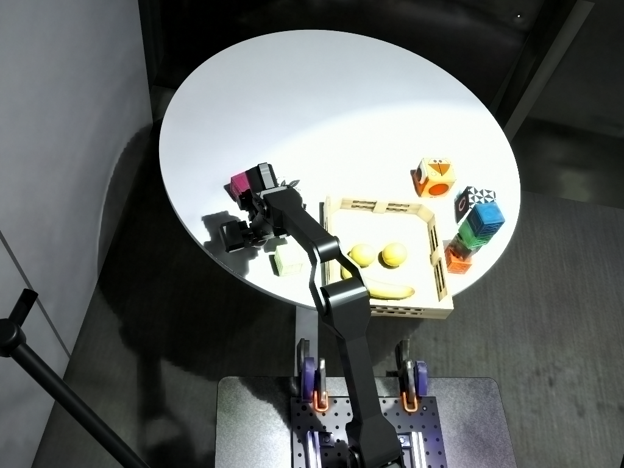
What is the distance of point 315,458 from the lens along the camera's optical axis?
1044 mm

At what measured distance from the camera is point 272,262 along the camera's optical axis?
4.322 feet

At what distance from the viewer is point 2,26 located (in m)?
1.103

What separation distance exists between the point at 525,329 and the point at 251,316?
103.7 cm

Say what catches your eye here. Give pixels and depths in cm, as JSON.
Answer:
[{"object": "yellow fruit", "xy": [366, 250], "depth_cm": 131.2}, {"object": "grey block", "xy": [456, 245], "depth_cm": 133.3}, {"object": "blue block", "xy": [479, 225], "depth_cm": 122.2}, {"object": "yellow green toy block", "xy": [293, 261], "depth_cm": 126.6}]

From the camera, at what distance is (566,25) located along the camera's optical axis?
73.32 inches

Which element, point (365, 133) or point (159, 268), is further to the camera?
point (159, 268)

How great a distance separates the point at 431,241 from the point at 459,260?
0.336 ft

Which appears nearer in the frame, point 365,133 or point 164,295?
point 365,133

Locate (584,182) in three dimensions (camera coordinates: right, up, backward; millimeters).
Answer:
(1180, 223, -2470)

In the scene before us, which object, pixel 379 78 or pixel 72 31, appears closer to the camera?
pixel 72 31

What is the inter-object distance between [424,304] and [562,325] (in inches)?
47.12

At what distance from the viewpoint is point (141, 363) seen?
185.7 centimetres

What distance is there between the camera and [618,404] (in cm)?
204.9

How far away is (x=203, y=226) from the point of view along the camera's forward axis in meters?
1.341

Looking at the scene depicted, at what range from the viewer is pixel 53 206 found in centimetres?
149.8

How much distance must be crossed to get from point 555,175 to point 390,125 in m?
1.164

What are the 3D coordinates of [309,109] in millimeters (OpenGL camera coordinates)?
(-6, 351, -1611)
